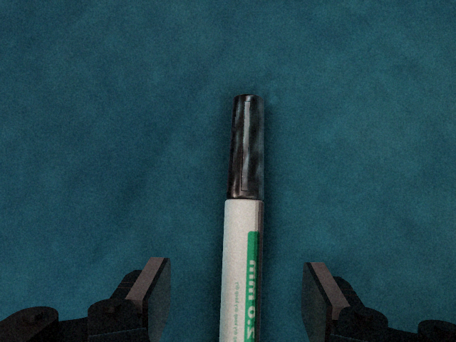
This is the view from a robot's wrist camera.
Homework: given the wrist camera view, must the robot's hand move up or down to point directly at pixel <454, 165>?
Up, toward pixel <454, 165>.

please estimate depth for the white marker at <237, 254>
0.163 metres from the camera.

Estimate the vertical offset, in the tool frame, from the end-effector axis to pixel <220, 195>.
The up/down offset of pixel <220, 195> from the tool axis, in the gripper's own frame, is 0.027 metres up.

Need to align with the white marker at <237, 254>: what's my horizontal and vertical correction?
It needs 0.001 metres to the right and 0.008 metres up.

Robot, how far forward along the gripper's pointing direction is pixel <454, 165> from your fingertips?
Roughly 0.041 metres ahead of the tips.

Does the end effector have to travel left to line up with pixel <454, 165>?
no

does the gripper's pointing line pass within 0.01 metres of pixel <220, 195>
no

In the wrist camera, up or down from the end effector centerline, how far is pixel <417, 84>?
Shift 0.075 metres up to line up.

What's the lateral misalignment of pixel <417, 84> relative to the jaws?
My estimate is 0.082 metres to the right.

